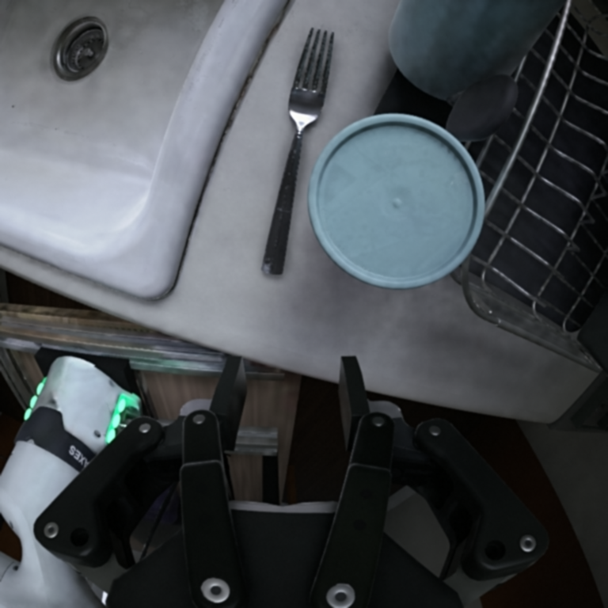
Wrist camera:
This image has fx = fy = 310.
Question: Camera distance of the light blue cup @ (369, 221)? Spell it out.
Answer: nine centimetres

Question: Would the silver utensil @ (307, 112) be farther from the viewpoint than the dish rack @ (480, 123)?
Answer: yes

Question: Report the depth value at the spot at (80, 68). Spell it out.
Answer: twenty-nine centimetres

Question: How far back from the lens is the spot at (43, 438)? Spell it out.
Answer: twenty-four centimetres

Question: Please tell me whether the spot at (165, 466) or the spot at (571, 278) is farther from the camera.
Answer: the spot at (571, 278)

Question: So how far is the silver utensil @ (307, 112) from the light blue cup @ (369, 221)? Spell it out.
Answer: sixteen centimetres

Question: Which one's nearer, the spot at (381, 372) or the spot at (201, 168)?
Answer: the spot at (201, 168)

